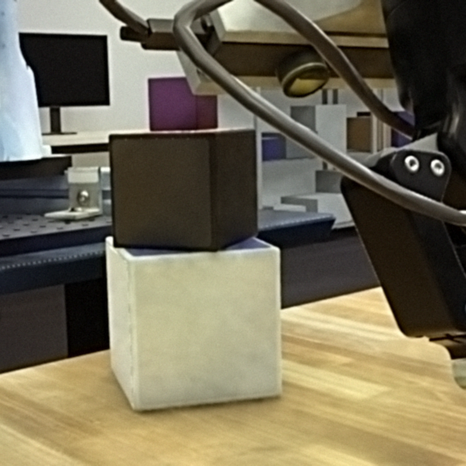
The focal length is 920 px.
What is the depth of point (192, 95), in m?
0.424
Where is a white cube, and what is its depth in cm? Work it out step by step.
Pixel: (171, 330)
Edges: (192, 251), (195, 405)
Apparent size = sqrt((195 - 192)^2 + (405 - 251)^2) = 154 px
Actual size: about 7.1 cm
Distance = focal length * actual size / apparent size = 920 * 7.1 / 154 = 42.4 cm
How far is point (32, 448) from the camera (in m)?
0.379
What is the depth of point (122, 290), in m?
0.430
